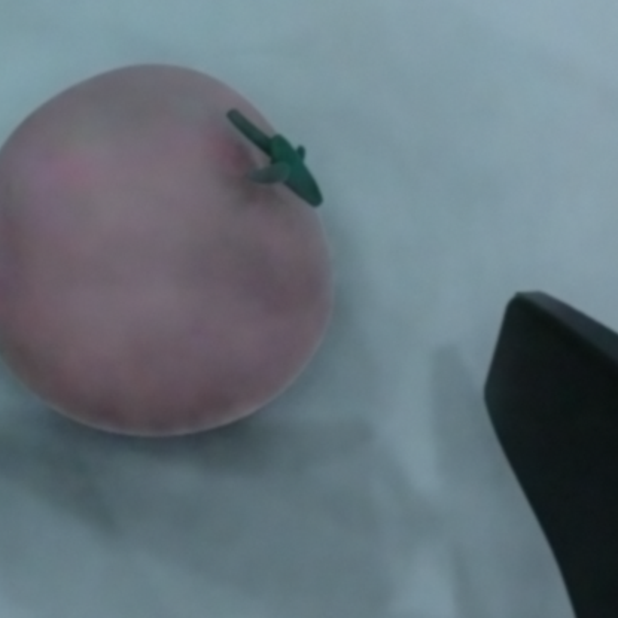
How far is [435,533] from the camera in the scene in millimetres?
145

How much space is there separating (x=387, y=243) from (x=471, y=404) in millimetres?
39

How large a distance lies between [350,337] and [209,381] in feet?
0.177

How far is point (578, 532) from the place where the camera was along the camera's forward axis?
95 mm

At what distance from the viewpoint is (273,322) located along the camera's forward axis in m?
0.103

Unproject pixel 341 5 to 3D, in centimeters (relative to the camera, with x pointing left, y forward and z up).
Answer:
(-1.1, 17.7, 7.7)

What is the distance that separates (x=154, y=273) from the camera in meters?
0.092

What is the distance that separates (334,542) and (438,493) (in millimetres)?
24

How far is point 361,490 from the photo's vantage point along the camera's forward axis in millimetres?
144

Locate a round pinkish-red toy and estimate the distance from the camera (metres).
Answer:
[203, 295], 0.095 metres

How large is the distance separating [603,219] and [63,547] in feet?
0.473

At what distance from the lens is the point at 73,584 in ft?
0.418

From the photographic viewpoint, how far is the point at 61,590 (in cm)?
12.6

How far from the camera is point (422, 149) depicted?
169mm

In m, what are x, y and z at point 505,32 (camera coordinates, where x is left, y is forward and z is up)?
(-0.056, 0.186, 0.072)
